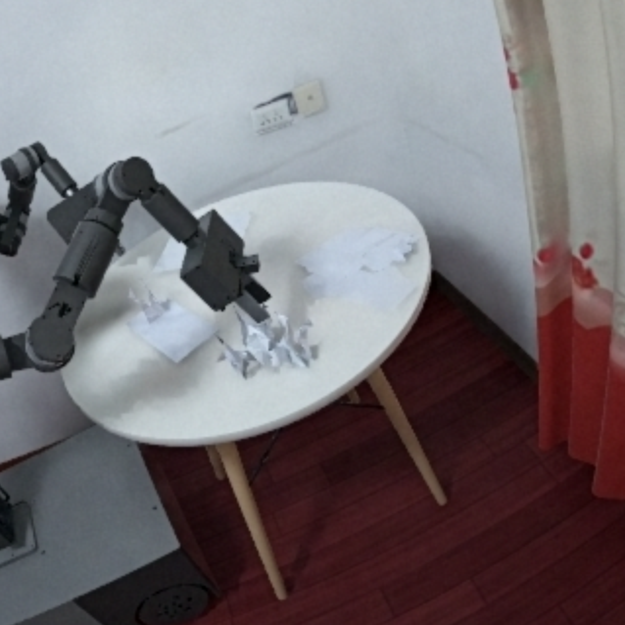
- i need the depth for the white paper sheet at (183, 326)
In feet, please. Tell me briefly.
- Somewhere near 3.8 feet.
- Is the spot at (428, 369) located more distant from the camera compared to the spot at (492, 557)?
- Yes.
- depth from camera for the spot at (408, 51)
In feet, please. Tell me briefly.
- About 5.1 feet from the camera.
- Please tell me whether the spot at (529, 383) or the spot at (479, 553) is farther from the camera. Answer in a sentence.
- It would be the spot at (529, 383).
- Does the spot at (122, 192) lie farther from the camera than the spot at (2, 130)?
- No.
